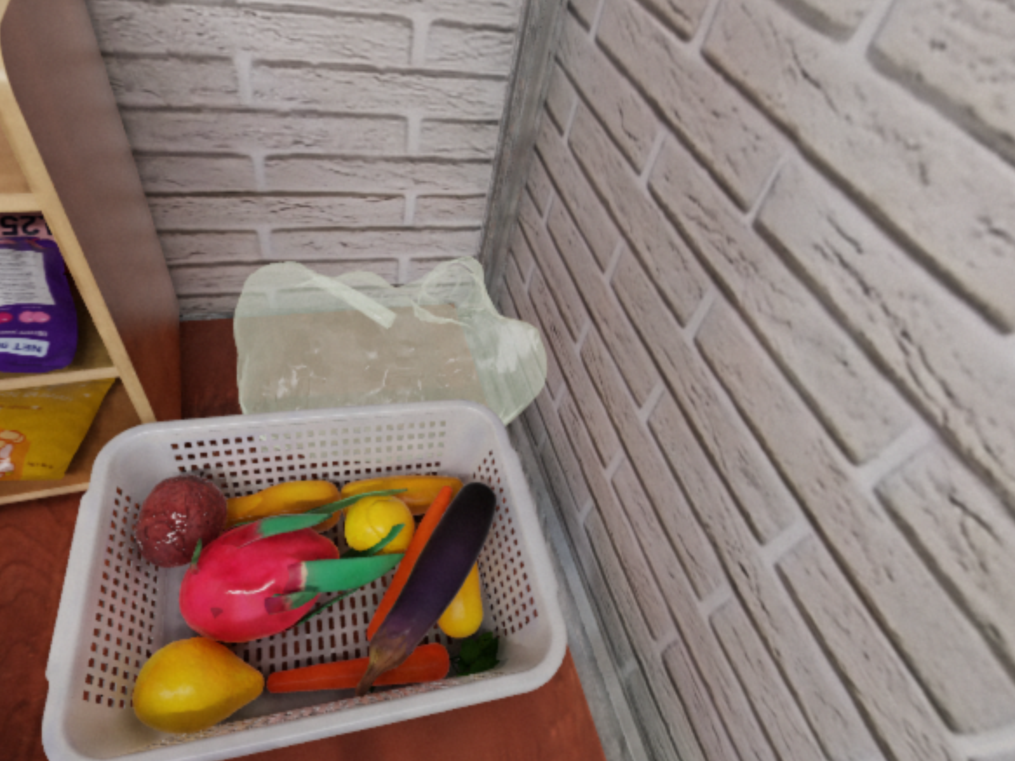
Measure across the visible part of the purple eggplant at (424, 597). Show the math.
Physical size ≈ 17.6 cm
Opposite edges: (380, 675), (489, 486)
Size in the image = √((489 - 380)² + (675 - 486)²) = 218 px
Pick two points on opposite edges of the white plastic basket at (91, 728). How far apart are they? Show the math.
Physical size ≈ 35.6 cm
Opposite edges: (57, 619), (537, 515)
Size in the image = √((537 - 57)² + (619 - 515)²) = 491 px
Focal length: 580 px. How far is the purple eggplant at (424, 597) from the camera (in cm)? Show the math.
Distance = focal length × physical size / size in the image = 580 × 17.6 / 218 = 46.8 cm
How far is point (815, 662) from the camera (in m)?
0.330
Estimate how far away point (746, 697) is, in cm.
39.3
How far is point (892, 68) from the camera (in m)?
0.250
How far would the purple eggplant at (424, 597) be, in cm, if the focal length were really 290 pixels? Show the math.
Distance = focal length × physical size / size in the image = 290 × 17.6 / 218 = 23.4 cm
